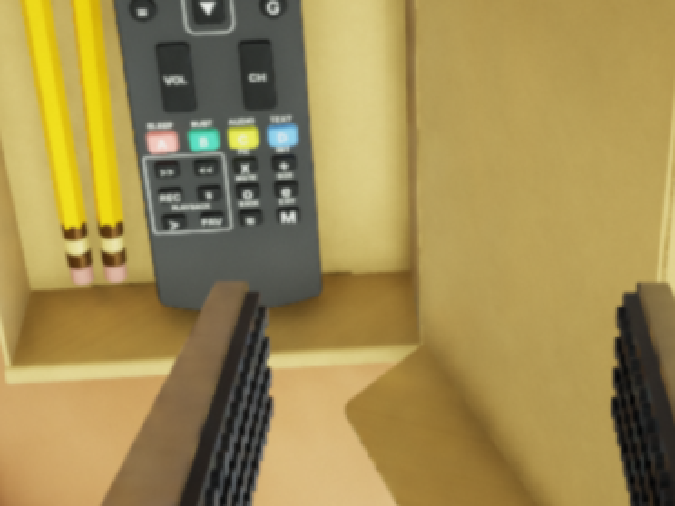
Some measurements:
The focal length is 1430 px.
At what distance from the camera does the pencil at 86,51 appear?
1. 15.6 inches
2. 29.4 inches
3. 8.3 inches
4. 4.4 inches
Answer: 1
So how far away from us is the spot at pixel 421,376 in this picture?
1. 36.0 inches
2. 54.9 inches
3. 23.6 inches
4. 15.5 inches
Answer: 4
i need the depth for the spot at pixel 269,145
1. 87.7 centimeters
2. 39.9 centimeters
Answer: 2
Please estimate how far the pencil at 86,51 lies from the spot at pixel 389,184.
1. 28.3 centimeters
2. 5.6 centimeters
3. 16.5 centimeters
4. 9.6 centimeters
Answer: 4
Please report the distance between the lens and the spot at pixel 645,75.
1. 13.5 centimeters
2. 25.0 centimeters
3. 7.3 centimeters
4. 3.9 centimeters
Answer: 2
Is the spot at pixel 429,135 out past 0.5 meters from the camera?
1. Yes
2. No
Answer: 2
